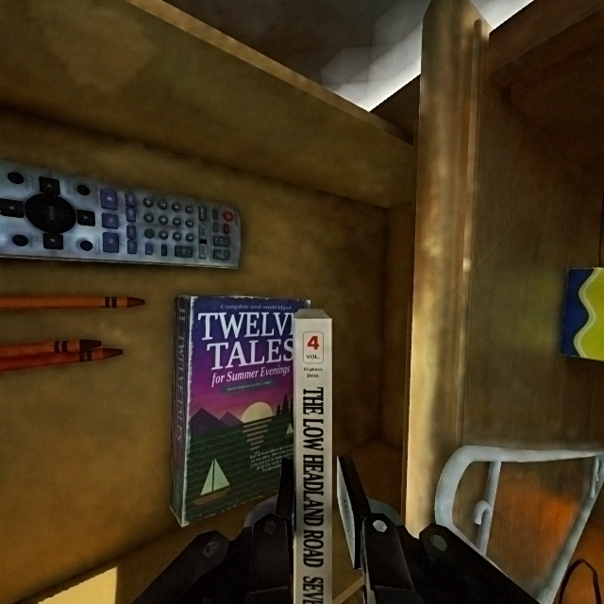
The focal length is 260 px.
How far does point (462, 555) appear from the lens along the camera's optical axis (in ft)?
0.263

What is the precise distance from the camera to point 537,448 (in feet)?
0.654

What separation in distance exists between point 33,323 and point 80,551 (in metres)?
0.162

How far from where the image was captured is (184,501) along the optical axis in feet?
0.614

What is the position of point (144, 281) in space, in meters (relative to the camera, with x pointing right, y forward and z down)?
(-0.116, 0.192, -0.015)

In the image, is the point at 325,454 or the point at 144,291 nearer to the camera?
the point at 325,454

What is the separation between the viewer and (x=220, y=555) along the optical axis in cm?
8.1

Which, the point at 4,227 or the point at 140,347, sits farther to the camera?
the point at 140,347

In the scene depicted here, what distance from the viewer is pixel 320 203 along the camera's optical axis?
0.900 ft

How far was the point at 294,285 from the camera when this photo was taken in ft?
0.862

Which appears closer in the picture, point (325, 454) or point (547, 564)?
point (325, 454)

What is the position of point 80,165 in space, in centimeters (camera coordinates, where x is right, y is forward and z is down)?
(-14.4, 16.9, -8.9)

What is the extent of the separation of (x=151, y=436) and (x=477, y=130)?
0.284 meters

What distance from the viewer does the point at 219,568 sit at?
0.079 metres

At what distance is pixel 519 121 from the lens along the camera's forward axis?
150 mm

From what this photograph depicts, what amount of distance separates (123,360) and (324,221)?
0.719ft

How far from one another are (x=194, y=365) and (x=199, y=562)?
0.123 metres
